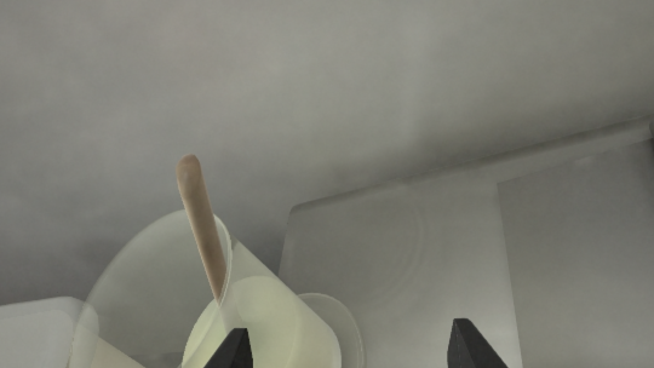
1. Note to self: check how much farther the surface at (630, 159) is from the camera than the pastry brush located at (205, 229). A rough figure will do. Reply in plain English.
The front-to-back separation from the pastry brush located at (205, 229) back to the surface at (630, 159) is 10 centimeters.
2. what depth is the surface at (491, 157) at
A rough figure will do. Reply in plain English.
The camera is separated from the surface at (491, 157) by 37 centimeters.
3. Give me the depth of the surface at (32, 141). A rough figure will do. Reply in plain English.
The range from the camera to the surface at (32, 141) is 49 centimeters.
